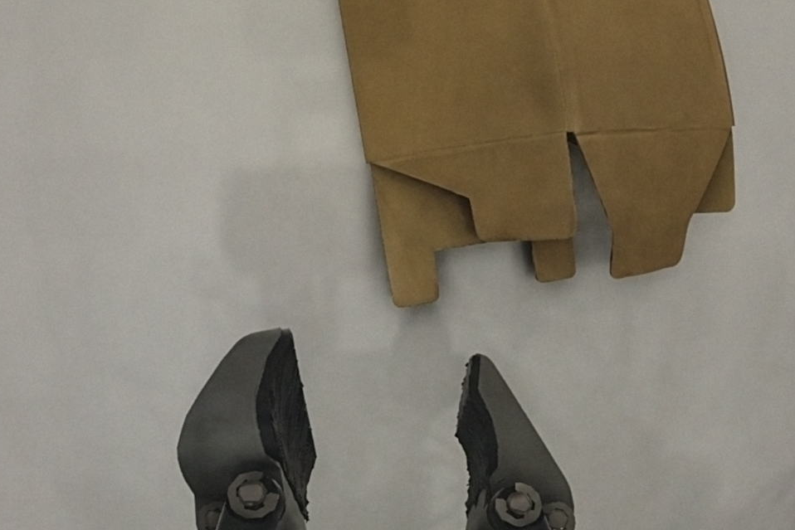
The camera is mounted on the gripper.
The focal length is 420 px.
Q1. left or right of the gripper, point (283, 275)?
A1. Left, no doubt.

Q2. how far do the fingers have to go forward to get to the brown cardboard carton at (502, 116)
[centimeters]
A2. Roughly 5.9 cm ahead of the tips.

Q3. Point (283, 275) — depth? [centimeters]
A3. Close to 17.5 cm.

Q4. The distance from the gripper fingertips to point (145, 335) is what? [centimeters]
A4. My estimate: 13.1 cm.

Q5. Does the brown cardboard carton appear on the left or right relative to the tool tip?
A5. It's right for the brown cardboard carton.

